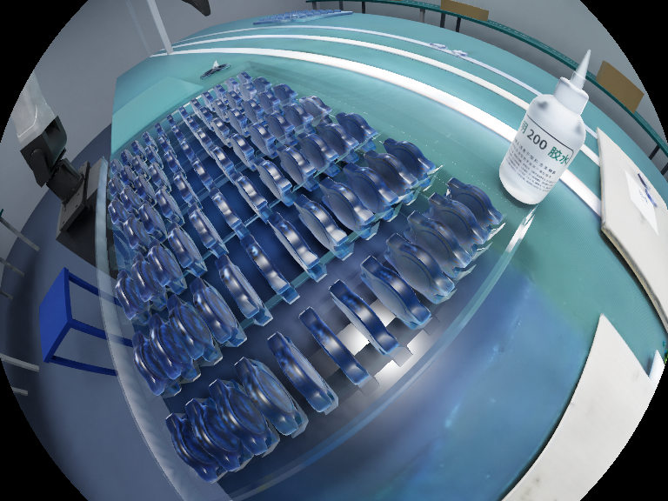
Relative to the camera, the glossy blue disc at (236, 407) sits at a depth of 0.096 m.
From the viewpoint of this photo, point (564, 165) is 0.117 m away.
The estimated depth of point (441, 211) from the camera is 0.139 m.
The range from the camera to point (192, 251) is 0.153 m.
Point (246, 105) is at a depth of 0.222 m.
